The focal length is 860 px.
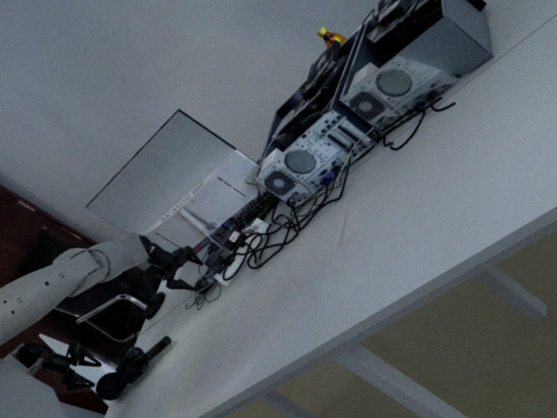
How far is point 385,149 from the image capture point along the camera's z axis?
2208 mm

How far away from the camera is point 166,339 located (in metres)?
2.679

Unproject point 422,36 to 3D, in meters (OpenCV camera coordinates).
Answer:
(0.335, -0.403, 2.003)

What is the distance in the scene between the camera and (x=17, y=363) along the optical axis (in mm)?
2694

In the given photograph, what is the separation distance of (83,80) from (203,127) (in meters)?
1.996

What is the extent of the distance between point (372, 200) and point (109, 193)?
3.379 ft

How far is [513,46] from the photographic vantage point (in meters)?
1.943

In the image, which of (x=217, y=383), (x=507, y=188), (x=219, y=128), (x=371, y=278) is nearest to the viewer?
(x=507, y=188)

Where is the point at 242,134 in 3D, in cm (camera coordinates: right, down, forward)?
(-18.1, -36.8, 427.5)

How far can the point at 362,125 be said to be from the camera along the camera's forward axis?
2.259 meters

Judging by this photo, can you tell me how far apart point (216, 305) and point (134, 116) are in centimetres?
202.0

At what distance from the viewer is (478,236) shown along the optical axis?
1.592 metres

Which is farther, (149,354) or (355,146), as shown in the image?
(149,354)

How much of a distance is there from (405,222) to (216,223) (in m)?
0.958

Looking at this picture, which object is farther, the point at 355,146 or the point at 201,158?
the point at 201,158

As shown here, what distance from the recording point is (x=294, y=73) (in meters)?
3.922

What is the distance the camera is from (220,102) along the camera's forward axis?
4158mm

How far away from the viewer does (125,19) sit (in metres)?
3.941

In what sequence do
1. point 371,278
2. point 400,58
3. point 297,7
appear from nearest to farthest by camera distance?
point 371,278 → point 400,58 → point 297,7

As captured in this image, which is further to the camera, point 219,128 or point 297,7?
point 219,128

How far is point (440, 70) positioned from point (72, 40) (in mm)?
2507

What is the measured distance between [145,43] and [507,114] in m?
2.550

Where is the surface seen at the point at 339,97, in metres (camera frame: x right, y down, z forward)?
(0.160, -0.293, 2.251)
